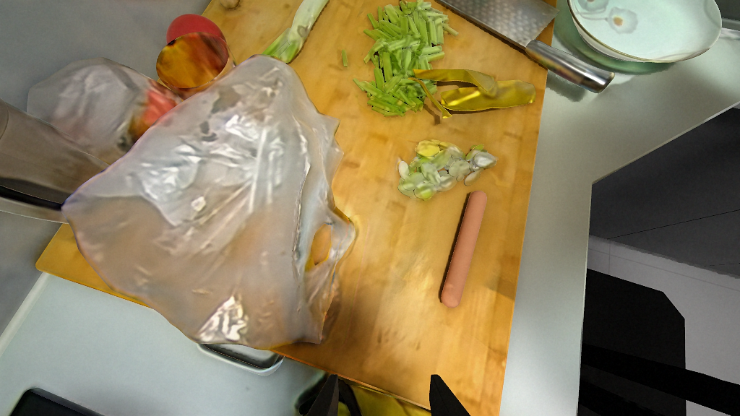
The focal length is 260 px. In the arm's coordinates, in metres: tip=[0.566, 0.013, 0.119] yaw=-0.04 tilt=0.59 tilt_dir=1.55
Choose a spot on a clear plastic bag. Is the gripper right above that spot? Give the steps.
Clear plastic bag: pixel (239, 236)
Where the gripper would land: (378, 331)
Offset right in the image ~ -0.113 m
Offset up in the image ~ 0.081 m
Image right, in the arm's axes = (cos(yaw), sin(yaw)) = (cos(-0.04), sin(-0.04)) = (0.999, -0.040)
Image up, in the arm's axes = (-sin(yaw), cos(yaw)) = (0.040, 0.999)
Move = offset right * image right + offset up * image up = -0.113 * (0.999, -0.040) + 0.081 * (0.040, 0.999) = (-0.110, 0.085) m
Goal = tip + move = (0.566, 0.013) + (-0.110, 0.085) = (0.456, 0.098) m
Distance to move = sqrt((-0.110)**2 + 0.085**2) = 0.139 m
Lined up (within 0.02 m)? 0.139 >= 0.02, so no
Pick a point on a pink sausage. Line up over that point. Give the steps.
Pink sausage: pixel (473, 217)
Where the gripper would land: (378, 331)
Offset right in the image ~ 0.102 m
Offset up in the image ~ 0.111 m
Image right, in the arm's axes = (cos(yaw), sin(yaw)) = (cos(-0.04), sin(-0.04)) = (0.999, -0.040)
Image up, in the arm's axes = (-sin(yaw), cos(yaw)) = (0.040, 0.999)
Move = offset right * image right + offset up * image up = 0.102 * (0.999, -0.040) + 0.111 * (0.040, 0.999) = (0.106, 0.107) m
Goal = tip + move = (0.566, 0.013) + (0.106, 0.107) = (0.672, 0.120) m
Distance to move = sqrt(0.106**2 + 0.107**2) = 0.151 m
Lined up already (within 0.02 m)? 0.151 >= 0.02, so no
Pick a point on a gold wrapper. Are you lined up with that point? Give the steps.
Gold wrapper: pixel (514, 89)
Where the gripper would land: (378, 331)
Offset right in the image ~ 0.175 m
Offset up in the image ~ 0.278 m
Image right, in the arm's axes = (cos(yaw), sin(yaw)) = (cos(-0.04), sin(-0.04)) = (0.999, -0.040)
Image up, in the arm's axes = (-sin(yaw), cos(yaw)) = (0.040, 0.999)
Move = offset right * image right + offset up * image up = 0.175 * (0.999, -0.040) + 0.278 * (0.040, 0.999) = (0.186, 0.271) m
Goal = tip + move = (0.566, 0.013) + (0.186, 0.271) = (0.752, 0.284) m
Distance to move = sqrt(0.186**2 + 0.271**2) = 0.329 m
Lined up (within 0.02 m)? 0.329 >= 0.02, so no
